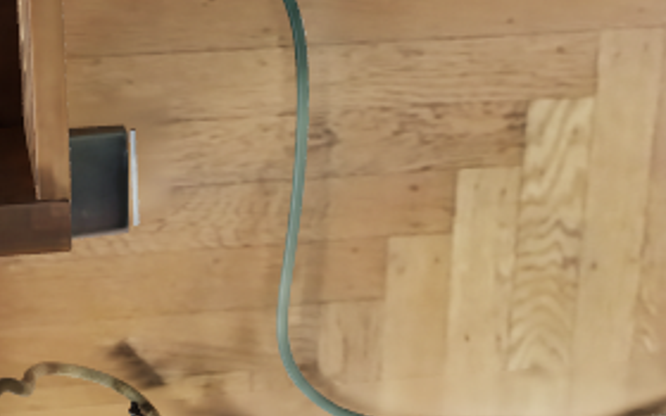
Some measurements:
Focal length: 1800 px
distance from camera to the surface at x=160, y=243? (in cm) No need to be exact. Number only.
133
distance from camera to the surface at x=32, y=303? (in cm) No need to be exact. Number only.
132
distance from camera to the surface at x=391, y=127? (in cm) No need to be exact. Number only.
133
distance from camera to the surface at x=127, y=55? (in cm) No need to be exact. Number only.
127
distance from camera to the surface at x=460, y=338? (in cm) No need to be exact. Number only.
141
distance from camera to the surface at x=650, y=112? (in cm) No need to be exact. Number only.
137
